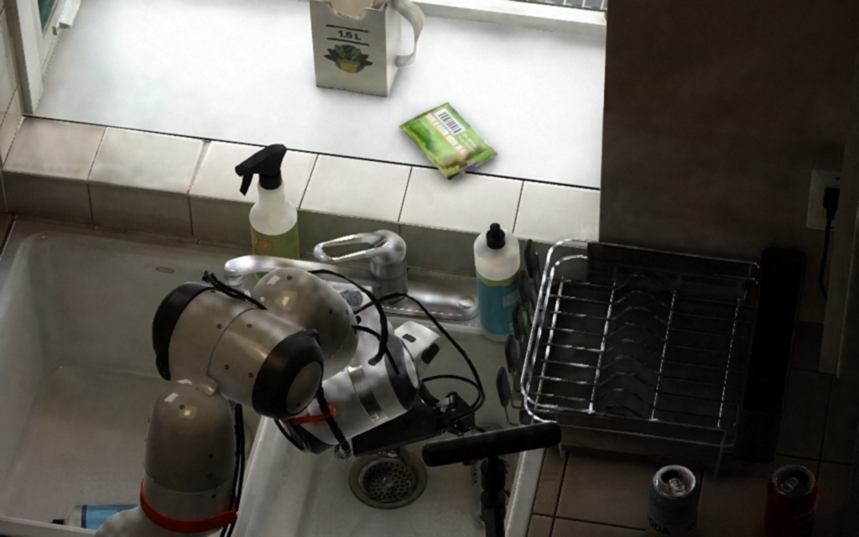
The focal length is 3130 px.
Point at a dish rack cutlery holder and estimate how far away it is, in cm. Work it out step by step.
Position in the image: (782, 272)
Edges: (745, 351), (792, 359)
Size in the image = sqrt((792 - 745)^2 + (359 - 351)^2) = 48 px
Physical size ≈ 6.2 cm
Depth = focal length * physical size / size in the image = 3130 * 6.2 / 48 = 404.3 cm
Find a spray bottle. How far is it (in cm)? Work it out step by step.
Position in the image: (275, 224)
Edges: (250, 222), (296, 219)
Size in the image = sqrt((296 - 250)^2 + (222 - 219)^2) = 46 px
Physical size ≈ 6.5 cm
Depth = focal length * physical size / size in the image = 3130 * 6.5 / 46 = 442.3 cm
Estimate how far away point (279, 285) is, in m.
3.758
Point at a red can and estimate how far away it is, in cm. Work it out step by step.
Position in the image: (795, 492)
Edges: (765, 498), (817, 504)
Size in the image = sqrt((817 - 765)^2 + (504 - 498)^2) = 52 px
Physical size ≈ 6.6 cm
Depth = focal length * physical size / size in the image = 3130 * 6.6 / 52 = 397.3 cm
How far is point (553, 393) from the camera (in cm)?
428.2
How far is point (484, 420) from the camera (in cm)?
448.7
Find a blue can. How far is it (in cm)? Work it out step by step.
Position in the image: (667, 492)
Edges: (647, 500), (698, 502)
Size in the image = sqrt((698 - 647)^2 + (502 - 500)^2) = 51 px
Physical size ≈ 6.6 cm
Depth = focal length * physical size / size in the image = 3130 * 6.6 / 51 = 405.1 cm
